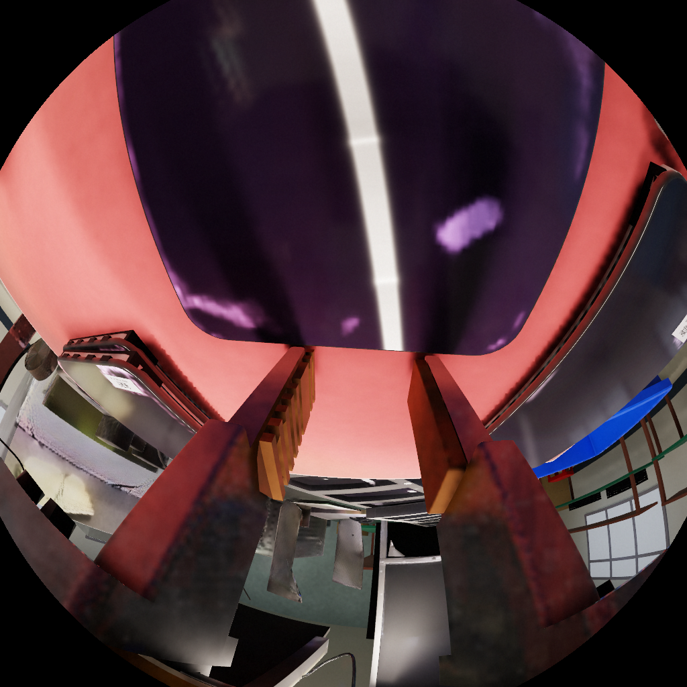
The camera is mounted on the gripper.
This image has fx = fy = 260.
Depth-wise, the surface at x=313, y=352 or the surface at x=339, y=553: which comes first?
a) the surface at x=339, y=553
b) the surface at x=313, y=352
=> b
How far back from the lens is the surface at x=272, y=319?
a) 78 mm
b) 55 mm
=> b
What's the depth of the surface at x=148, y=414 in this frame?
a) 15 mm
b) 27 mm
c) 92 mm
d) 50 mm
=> c
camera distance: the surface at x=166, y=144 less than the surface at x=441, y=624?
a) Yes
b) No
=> a
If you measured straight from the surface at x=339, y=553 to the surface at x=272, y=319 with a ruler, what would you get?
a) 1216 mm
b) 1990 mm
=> a
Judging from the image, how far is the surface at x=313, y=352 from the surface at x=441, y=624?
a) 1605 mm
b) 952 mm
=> b
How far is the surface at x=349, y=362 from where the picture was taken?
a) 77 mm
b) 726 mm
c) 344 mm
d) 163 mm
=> a
